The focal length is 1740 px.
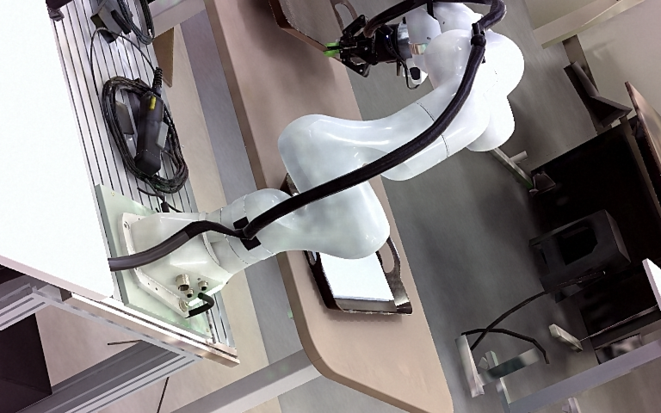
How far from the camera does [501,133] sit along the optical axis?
9.958 feet

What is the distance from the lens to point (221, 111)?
5685mm

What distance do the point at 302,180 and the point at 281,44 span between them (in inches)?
32.31

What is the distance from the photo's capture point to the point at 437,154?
2.913 metres

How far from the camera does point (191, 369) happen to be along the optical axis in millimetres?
4695

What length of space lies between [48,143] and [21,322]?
67.9 cm

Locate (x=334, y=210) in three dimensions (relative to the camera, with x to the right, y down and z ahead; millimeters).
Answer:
(6, 6, 2863)

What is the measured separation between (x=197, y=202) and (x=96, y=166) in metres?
2.224

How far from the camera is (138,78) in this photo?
10.719 ft

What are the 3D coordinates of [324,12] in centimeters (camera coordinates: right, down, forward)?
(-1.4, -42.1, 377.7)

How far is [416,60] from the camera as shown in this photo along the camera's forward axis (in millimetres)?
3415

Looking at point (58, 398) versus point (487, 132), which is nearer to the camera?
point (487, 132)

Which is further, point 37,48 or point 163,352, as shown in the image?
point 163,352

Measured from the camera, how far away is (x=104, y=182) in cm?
297.7

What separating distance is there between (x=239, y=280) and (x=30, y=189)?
105.90 inches

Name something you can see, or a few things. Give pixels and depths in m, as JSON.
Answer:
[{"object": "handheld enabling switch", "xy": [146, 139], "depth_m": 3.097}, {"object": "brown tray", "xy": [335, 304], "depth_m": 3.179}]

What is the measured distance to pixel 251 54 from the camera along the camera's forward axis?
135.97 inches

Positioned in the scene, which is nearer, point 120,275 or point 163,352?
point 120,275
